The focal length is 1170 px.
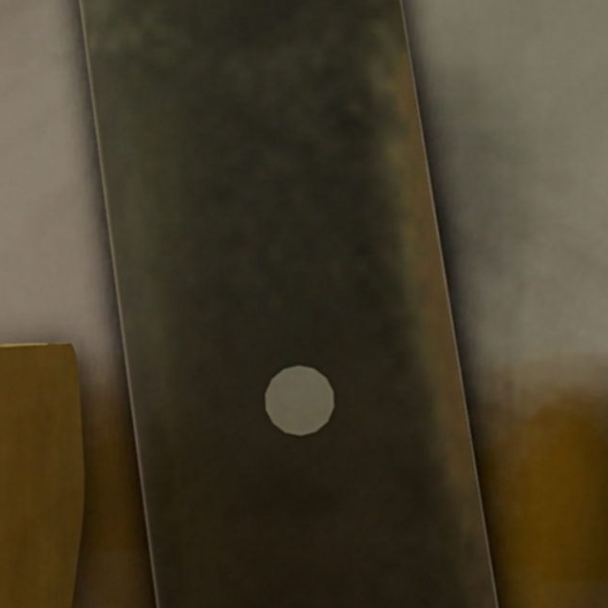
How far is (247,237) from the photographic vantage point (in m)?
0.095

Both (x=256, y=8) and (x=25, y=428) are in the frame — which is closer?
(x=25, y=428)

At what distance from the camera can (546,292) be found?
0.368 feet

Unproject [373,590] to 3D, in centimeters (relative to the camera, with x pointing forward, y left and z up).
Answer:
(9.2, -0.5, -2.3)

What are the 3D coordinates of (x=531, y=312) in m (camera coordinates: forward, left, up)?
(0.112, -0.022, -0.001)

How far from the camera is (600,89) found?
0.376 ft

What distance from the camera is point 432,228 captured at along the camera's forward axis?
9.8cm

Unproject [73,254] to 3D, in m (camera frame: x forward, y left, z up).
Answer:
(0.111, 0.022, 0.005)

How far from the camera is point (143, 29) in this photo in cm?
9.7

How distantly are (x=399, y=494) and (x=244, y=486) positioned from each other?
0.012 meters

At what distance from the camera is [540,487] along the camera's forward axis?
0.110 metres

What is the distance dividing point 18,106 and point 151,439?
3.8cm

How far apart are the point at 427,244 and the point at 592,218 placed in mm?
24

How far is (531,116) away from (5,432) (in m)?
0.069

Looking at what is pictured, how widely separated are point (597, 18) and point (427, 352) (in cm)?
4.2

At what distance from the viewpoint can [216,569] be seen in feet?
0.303

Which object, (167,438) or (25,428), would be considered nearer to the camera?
(25,428)

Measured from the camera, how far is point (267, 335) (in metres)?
0.094

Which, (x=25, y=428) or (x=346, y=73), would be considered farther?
(x=346, y=73)

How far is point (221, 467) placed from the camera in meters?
0.093
